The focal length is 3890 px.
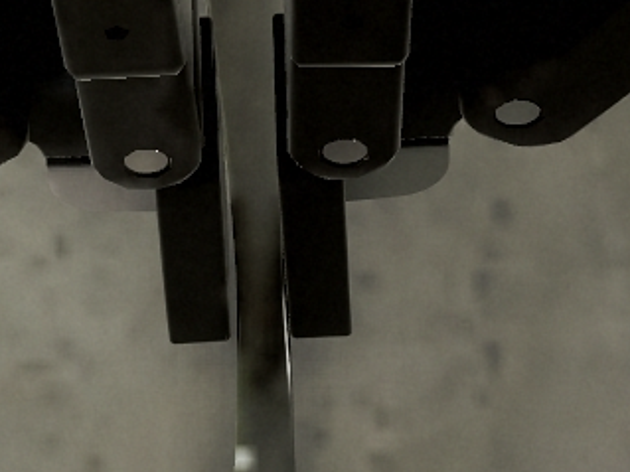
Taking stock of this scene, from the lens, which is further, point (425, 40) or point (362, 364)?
point (362, 364)

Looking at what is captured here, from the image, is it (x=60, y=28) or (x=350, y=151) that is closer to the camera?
(x=60, y=28)

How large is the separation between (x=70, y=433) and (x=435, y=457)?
0.044 m

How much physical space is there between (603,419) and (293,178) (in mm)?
69

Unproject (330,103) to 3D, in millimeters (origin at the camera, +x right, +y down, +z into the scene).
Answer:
(2, -14, 402)

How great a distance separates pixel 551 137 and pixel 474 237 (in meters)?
0.077

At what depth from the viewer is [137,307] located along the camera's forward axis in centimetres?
47.8

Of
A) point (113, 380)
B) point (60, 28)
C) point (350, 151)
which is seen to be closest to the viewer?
point (60, 28)

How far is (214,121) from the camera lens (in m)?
0.421

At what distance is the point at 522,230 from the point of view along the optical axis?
0.486 m

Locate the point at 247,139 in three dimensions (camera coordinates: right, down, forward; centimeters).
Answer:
(-0.8, -1.2, 46.4)

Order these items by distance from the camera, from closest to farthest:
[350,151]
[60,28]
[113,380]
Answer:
1. [60,28]
2. [350,151]
3. [113,380]

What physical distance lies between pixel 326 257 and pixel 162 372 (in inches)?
1.84

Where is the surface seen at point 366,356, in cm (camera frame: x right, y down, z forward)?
(0.6, 1.5, 47.4)

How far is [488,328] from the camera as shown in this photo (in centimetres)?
47.7

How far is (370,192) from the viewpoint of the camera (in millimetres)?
426

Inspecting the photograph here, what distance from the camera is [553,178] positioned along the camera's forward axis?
19.33 inches

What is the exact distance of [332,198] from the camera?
0.422 meters

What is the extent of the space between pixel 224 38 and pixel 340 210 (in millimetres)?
57

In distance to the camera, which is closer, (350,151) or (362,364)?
(350,151)

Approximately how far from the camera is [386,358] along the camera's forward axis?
474mm

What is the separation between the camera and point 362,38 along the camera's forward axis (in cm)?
38.5
